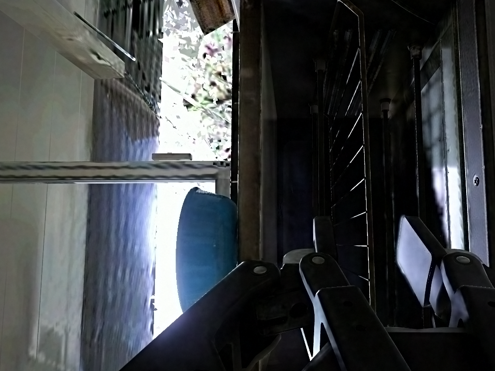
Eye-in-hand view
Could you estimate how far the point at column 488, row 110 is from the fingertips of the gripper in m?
Roughly 0.181 meters.
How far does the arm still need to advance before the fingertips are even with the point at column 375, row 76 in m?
Roughly 0.335 meters.
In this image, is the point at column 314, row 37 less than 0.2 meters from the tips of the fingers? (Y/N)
N.
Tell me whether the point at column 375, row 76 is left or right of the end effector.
Right.
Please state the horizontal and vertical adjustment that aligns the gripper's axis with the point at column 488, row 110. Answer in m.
0.113 meters right, 0.037 meters up.
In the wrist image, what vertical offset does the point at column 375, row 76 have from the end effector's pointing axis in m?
0.053 meters up.
